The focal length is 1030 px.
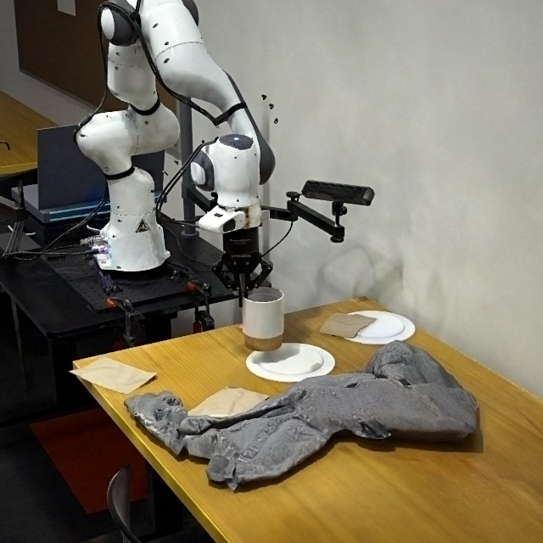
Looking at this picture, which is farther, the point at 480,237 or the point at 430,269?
the point at 430,269

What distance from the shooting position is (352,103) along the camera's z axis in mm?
2533

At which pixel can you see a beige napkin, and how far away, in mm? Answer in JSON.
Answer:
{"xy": [104, 377], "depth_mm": 2148}

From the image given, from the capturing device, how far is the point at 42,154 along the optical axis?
2.811 meters

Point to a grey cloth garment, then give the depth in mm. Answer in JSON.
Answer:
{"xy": [287, 424], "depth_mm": 1873}

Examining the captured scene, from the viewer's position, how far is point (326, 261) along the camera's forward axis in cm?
277.3

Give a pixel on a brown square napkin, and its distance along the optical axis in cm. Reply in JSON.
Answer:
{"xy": [346, 321], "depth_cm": 238.5}

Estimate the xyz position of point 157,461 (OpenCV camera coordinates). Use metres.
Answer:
(-0.204, 0.341, 1.847)

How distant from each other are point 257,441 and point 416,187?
79.4 centimetres

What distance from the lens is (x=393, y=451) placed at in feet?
6.121

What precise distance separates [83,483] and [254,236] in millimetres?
1443

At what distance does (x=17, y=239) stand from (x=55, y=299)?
439 millimetres

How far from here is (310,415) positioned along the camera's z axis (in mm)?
1907

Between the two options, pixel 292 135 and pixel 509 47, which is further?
pixel 292 135

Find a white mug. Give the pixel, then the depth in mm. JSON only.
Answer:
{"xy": [260, 313], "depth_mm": 2132}

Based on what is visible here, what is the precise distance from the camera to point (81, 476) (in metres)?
3.251

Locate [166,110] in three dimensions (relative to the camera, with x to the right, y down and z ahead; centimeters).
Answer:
(-25.3, -38.9, 249.7)

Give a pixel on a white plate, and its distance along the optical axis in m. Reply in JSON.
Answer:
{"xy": [397, 330], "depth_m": 2.340}

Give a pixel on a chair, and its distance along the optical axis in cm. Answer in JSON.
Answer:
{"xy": [115, 494], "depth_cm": 173.1}

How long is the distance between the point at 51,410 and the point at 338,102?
4.917ft

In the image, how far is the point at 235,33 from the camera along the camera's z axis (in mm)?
3002

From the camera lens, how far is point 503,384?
211.1 cm

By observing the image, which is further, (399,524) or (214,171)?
(214,171)
